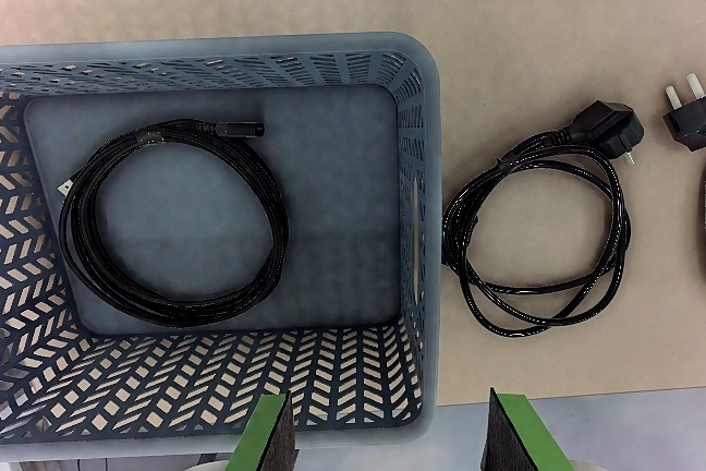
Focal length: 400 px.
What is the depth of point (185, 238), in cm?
33.0
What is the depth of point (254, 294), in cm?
32.2
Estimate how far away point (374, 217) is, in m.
0.327
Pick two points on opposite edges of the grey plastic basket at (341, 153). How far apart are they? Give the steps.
Real size ~ 22.8 cm
Edge pixels: (191, 38), (206, 453)
Size in the image = sqrt((206 - 191)**2 + (453 - 38)**2) = 415 px
